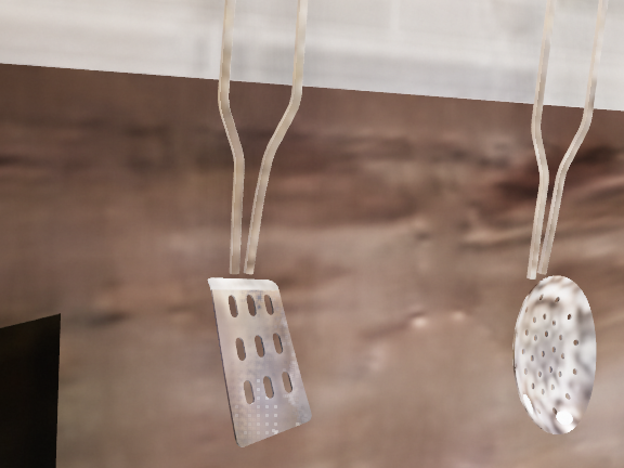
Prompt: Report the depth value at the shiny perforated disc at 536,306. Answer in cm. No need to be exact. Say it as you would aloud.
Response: Twenty-eight centimetres

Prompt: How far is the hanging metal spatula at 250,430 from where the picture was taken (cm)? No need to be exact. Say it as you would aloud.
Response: Twenty-three centimetres

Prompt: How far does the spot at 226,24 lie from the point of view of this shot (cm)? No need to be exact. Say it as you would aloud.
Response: Twenty-three centimetres

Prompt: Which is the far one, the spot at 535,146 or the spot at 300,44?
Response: The spot at 535,146

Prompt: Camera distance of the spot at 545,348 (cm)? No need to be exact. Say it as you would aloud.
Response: Twenty-nine centimetres

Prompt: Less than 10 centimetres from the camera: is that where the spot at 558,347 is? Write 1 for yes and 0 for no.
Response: 0

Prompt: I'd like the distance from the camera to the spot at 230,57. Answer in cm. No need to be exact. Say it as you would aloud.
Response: Twenty-three centimetres

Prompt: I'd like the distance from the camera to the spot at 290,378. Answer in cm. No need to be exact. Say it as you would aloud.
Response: Twenty-five centimetres

